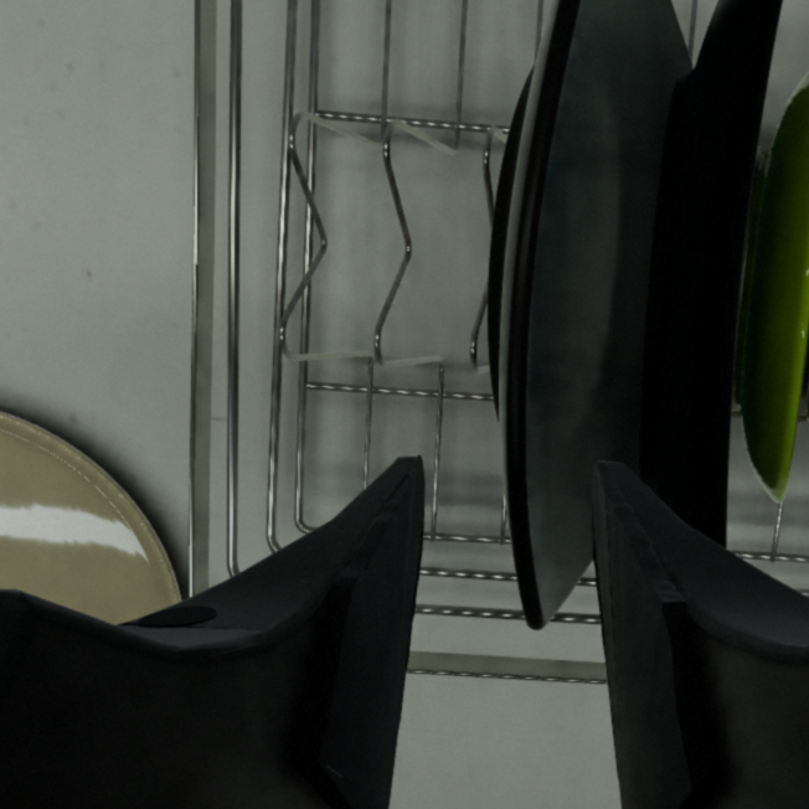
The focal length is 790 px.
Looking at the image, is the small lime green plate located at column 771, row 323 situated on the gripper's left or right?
Right.
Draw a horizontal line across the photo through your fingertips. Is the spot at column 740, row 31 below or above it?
Above.
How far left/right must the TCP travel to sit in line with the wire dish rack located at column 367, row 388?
6.3 centimetres left.
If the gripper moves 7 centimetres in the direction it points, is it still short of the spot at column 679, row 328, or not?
No.
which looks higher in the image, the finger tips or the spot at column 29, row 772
The finger tips.
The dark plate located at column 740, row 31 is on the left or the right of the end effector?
Right.
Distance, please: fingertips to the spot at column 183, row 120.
27.7 centimetres.
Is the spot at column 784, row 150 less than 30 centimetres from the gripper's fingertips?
Yes.
